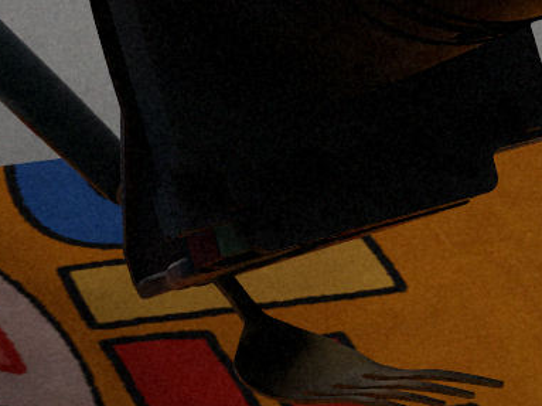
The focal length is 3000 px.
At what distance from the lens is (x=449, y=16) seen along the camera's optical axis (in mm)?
458

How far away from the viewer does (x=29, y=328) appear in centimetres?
67.8

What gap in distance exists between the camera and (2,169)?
2.421 ft

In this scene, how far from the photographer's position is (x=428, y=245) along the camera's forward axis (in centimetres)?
71.7

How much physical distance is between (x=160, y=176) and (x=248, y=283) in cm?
18.9

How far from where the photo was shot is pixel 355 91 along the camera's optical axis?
512 millimetres

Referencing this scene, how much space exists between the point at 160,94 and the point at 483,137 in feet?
0.21

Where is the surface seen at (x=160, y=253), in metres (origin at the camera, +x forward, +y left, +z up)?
(0.591, 0.022, -0.010)

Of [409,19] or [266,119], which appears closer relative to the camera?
[409,19]

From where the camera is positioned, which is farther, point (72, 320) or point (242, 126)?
point (72, 320)

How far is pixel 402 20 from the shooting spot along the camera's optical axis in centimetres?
46.6

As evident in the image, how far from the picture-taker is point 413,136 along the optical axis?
528 mm

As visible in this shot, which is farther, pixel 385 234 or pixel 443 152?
pixel 385 234

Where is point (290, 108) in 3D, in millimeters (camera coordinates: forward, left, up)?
(513, -3, 16)

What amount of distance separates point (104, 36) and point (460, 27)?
0.367ft

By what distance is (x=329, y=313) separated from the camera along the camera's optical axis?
27.21 inches
